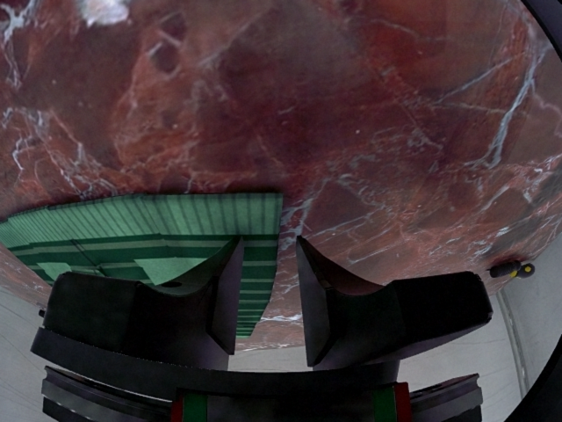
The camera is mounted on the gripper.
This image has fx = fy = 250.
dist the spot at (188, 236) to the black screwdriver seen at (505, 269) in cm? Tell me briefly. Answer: approx 38.4 centimetres
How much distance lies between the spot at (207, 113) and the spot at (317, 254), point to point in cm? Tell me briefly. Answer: Around 7.6 centimetres.
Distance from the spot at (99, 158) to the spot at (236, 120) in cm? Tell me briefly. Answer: They're about 7.1 centimetres apart.
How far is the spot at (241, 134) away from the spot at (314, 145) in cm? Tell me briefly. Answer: Close to 3.1 centimetres.
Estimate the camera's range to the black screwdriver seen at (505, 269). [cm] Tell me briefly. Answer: About 24.0 centimetres.
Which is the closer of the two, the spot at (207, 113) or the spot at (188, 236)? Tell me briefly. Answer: The closer one is the spot at (207, 113).
